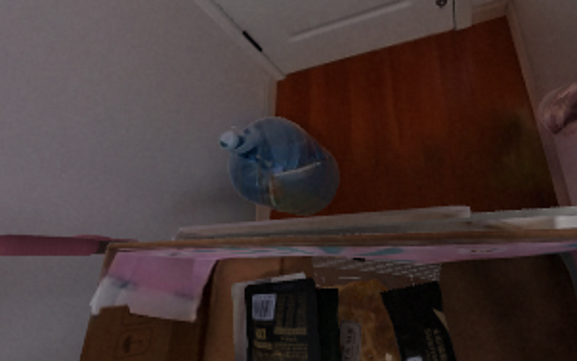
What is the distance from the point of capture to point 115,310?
253 mm

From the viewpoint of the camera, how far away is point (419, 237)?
131 mm

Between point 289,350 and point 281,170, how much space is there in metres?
0.636

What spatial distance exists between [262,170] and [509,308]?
697mm

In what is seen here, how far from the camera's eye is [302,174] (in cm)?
86.5

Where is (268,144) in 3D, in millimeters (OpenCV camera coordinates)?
(-34, -101, 835)

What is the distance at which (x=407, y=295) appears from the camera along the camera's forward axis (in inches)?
7.35

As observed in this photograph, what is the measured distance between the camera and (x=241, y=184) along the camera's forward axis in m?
0.881

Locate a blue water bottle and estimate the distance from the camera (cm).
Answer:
[283,182], 84.2 cm

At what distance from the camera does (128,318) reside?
0.260 meters

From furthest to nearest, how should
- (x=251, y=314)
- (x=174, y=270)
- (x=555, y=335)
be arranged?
(x=174, y=270), (x=251, y=314), (x=555, y=335)

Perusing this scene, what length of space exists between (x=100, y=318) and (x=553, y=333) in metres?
0.308

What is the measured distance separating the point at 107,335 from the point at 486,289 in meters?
0.273

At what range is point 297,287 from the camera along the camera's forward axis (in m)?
0.222

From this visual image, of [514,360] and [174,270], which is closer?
[514,360]

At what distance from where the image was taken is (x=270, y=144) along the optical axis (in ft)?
2.740

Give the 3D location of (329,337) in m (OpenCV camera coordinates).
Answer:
(0.033, 0.104, 0.198)

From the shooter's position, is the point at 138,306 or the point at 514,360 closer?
the point at 514,360
